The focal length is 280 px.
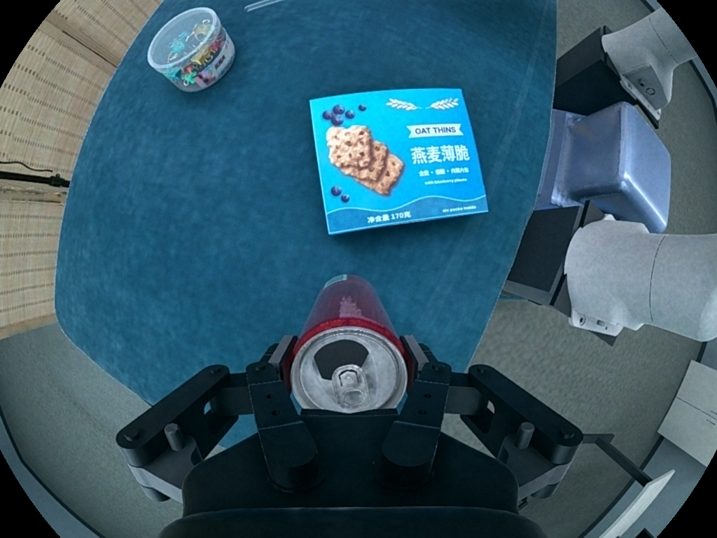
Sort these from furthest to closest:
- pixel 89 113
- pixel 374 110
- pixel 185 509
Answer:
pixel 89 113, pixel 374 110, pixel 185 509

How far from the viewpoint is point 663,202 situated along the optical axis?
0.926ft

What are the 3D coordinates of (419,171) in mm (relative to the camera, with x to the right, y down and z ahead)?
(58, -92, 245)

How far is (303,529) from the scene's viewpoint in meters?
0.019

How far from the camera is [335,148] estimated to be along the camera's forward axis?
23.9 cm

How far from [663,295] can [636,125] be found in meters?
0.360

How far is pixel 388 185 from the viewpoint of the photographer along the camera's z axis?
24.5 cm

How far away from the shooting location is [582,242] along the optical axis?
0.290 m

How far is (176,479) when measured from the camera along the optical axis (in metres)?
0.046

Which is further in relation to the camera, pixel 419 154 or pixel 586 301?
pixel 586 301

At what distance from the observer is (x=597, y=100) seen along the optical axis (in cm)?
38.3

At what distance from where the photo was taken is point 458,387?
0.323 feet

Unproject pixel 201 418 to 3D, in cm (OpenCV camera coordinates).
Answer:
(-5.5, 5.2, 7.6)

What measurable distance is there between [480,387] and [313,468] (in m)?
0.070

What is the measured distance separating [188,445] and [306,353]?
66 mm

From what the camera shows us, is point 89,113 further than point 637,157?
Yes

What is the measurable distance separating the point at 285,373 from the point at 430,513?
0.340ft
